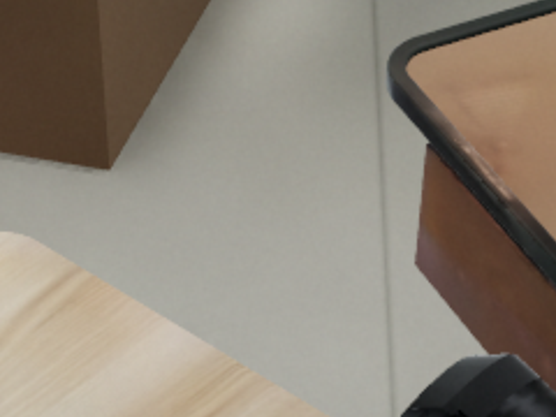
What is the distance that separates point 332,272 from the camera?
4.141m

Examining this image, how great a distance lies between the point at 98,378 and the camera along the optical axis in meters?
2.965

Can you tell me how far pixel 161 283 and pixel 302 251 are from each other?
0.137 m

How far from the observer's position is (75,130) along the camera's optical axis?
419.7cm

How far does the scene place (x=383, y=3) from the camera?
444.2 cm

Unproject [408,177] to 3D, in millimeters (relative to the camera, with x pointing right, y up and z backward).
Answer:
(121, 29, -4246)

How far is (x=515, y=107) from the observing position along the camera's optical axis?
3.186m

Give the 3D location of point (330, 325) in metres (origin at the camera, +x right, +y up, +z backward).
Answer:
(0.046, -0.104, -4.086)

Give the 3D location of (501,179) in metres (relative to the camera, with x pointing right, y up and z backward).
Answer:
(0.152, 0.020, -3.117)

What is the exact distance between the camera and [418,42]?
322.9 centimetres

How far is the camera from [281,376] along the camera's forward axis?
403.3 cm

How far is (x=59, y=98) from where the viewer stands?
4170 millimetres

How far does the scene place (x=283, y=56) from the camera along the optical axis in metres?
4.373
